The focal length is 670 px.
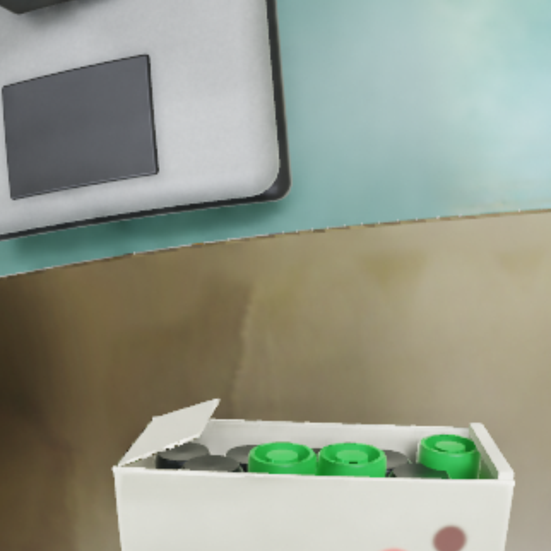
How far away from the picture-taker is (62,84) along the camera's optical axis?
78.9 cm

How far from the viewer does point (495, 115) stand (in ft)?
3.05

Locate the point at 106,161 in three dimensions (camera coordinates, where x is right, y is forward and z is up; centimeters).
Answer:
(-20.3, 79.2, 14.1)

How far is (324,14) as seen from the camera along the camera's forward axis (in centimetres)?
94.4

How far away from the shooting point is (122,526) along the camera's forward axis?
12.6 centimetres

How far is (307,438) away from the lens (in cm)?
15.4

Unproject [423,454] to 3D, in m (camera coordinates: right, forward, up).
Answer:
(0.033, 0.141, -0.039)

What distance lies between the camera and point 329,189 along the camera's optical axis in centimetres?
96.7

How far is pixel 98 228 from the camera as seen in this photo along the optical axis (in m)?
1.01

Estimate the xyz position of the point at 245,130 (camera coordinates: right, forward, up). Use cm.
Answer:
(-3.6, 77.9, 17.0)

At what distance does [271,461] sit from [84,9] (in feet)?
2.59

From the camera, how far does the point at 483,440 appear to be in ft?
0.45

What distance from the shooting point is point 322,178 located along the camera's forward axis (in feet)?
3.17
